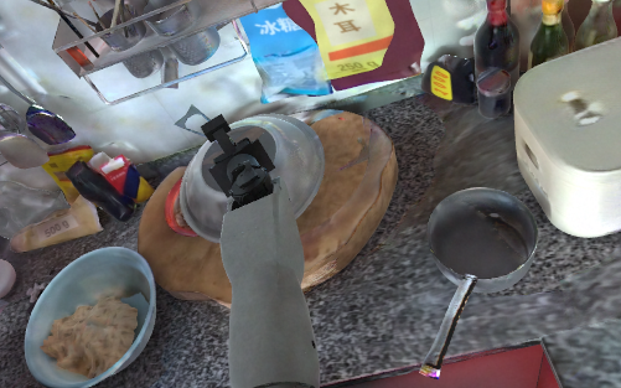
In this photo, does the pale yellow food packet located at <78, 223> lie less than 200 centimeters from the point the shot was taken from?
Yes
The point at <365, 387> — depth (centimetres)?
103.9 centimeters
Estimate the distance between the camera and the steel saucepan located at <493, 246>. Use centimetres.
93.8 centimeters
How far does the point at <36, 123> lie from the point of view of this shot (centimetres)?
102.4 centimeters
Judge whether the blue pouch located at <277, 39> lies more than 40 centimeters away from the camera.
Yes
Now find how far the blue pouch located at <277, 39> is from the pale yellow food packet located at <78, 223>. Use centimetres.
68.4 centimeters
Give the depth of the lumpy beige food located at <96, 326> relative to the camera. Use centimetres.
103.0 centimeters
Compute the depth of the point at <536, 186> in camera coordinates. Use centimetres.
91.1 centimeters
